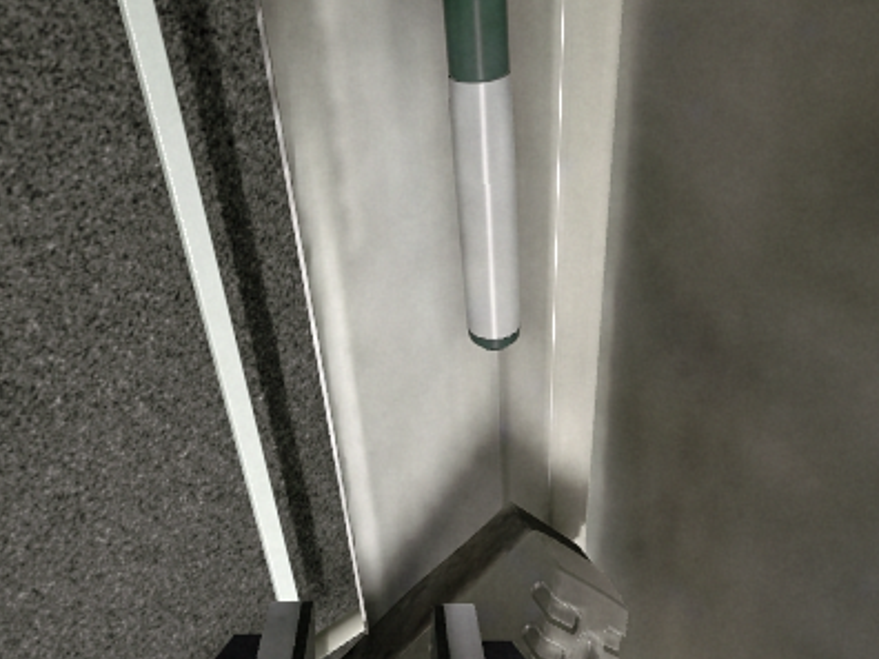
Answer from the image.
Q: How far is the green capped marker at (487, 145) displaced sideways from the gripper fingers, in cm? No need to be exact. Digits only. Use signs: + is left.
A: -3
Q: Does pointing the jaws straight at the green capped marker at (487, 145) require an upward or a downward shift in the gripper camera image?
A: up
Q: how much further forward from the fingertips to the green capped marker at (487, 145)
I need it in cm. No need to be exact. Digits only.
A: 11
